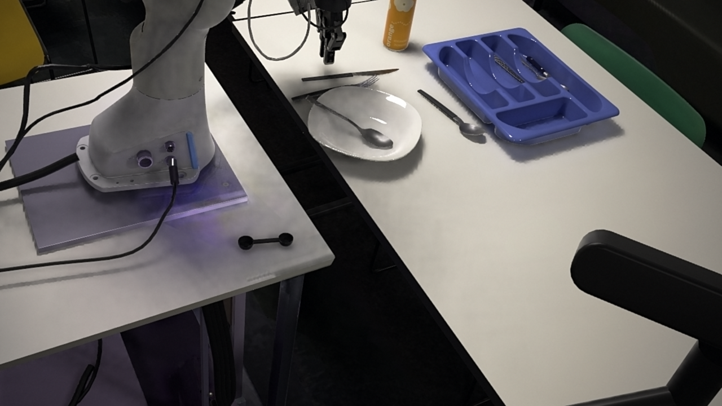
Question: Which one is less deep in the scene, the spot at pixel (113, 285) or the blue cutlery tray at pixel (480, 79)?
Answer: The closer one is the spot at pixel (113, 285).

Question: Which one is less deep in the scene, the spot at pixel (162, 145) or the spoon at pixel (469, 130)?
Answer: The closer one is the spot at pixel (162, 145).

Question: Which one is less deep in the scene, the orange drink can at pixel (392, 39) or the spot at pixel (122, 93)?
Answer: The closer one is the spot at pixel (122, 93).

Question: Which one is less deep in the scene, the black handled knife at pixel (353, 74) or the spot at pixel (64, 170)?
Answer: The closer one is the spot at pixel (64, 170).

